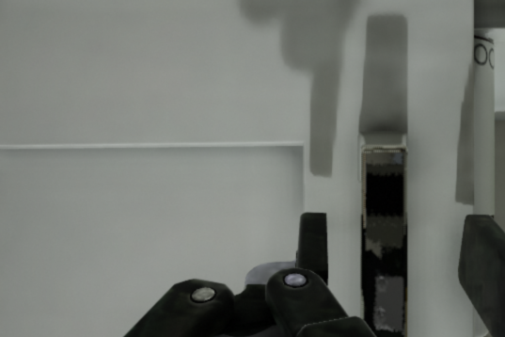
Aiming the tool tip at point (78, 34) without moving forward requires 0.104 metres left and 0.052 metres up.
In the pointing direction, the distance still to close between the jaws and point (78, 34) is 0.058 metres.
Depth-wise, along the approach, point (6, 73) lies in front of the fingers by 0.057 metres.
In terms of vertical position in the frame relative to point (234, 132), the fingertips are further down.
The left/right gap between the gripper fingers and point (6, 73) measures 0.131 metres left.
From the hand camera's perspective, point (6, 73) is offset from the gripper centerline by 0.038 metres up.
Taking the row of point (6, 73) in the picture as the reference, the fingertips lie below it.
